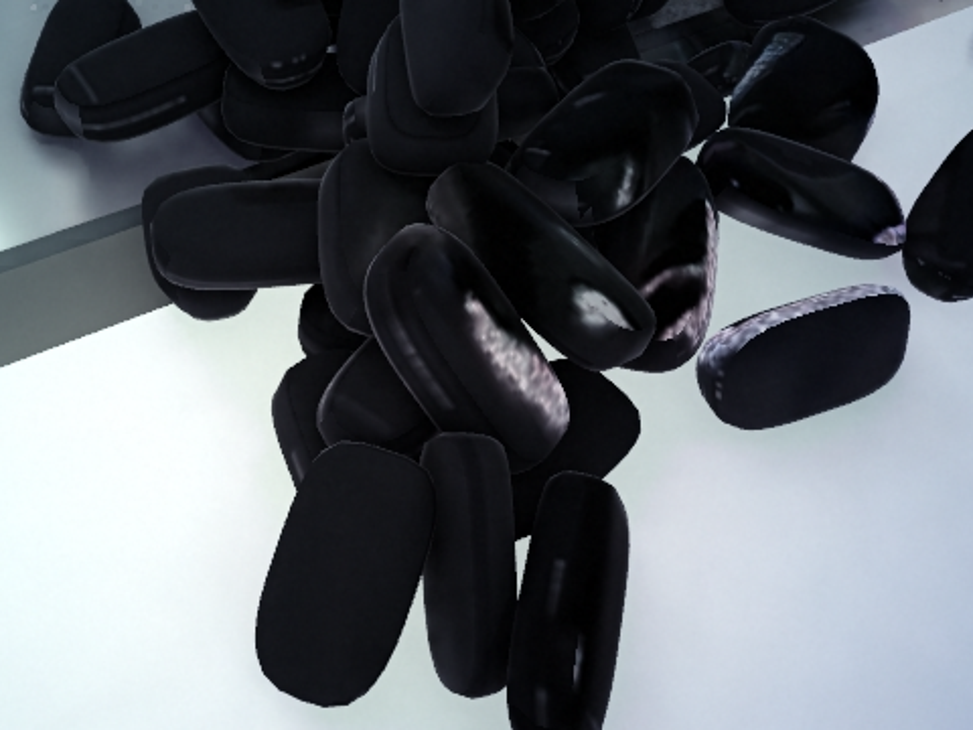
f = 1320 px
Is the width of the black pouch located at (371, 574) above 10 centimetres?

No

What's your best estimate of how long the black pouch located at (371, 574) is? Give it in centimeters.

14 centimetres

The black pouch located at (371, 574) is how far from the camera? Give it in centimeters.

72 centimetres

